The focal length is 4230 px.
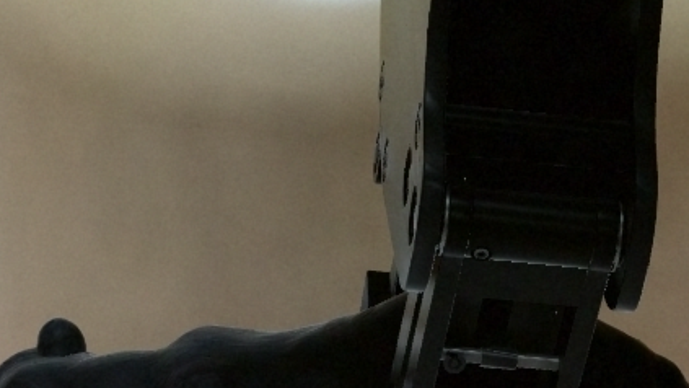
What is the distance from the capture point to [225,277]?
57.4 centimetres

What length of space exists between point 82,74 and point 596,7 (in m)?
0.109

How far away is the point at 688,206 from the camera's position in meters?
0.572

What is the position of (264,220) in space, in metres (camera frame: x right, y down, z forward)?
(-0.011, 0.004, 0.568)

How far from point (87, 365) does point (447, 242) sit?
84 millimetres

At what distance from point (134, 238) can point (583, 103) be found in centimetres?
12.5

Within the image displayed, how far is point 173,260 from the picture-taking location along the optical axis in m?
0.575

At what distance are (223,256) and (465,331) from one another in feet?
0.360

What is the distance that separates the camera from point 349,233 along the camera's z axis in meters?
0.569

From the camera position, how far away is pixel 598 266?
442mm

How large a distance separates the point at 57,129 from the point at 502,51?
0.120 metres

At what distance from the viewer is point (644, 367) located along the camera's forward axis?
50.2cm

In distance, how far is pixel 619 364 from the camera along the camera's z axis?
0.500 m

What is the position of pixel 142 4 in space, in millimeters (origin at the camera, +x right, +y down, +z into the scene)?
(-27, -25, 562)

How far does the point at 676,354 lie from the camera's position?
584 mm

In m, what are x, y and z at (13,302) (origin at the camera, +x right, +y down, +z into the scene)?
(-0.047, 0.015, 0.600)

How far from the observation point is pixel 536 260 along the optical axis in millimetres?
441
